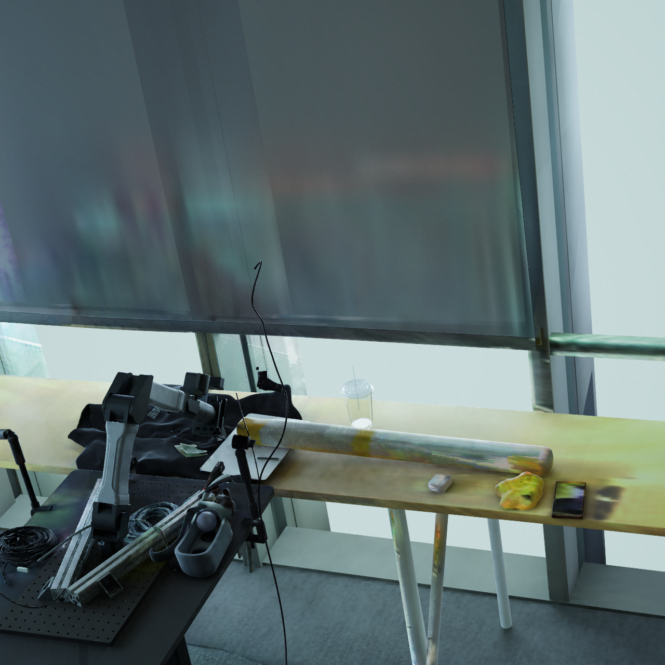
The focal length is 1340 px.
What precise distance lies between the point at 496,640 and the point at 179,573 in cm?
115.4

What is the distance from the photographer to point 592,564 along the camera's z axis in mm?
4090

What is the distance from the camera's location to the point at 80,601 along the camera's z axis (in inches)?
119.83

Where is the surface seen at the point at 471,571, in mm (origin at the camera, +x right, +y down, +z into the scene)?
(430, 739, 4147)

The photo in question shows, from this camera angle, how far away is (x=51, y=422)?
3950mm

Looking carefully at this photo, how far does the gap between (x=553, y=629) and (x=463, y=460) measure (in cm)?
78.3

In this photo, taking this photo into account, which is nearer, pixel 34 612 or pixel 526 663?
pixel 34 612

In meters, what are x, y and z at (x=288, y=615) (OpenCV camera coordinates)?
(-0.136, 0.867, 4.103)

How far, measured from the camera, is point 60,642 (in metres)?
2.971

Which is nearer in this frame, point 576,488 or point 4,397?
point 576,488

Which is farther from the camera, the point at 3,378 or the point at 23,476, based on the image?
the point at 3,378

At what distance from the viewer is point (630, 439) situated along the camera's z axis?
343.1 cm

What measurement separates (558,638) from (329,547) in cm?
86.1

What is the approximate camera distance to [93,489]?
351.7 centimetres

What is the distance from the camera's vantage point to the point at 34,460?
3.771 meters

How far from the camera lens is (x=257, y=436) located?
3597 mm

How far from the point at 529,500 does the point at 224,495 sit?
2.422 ft
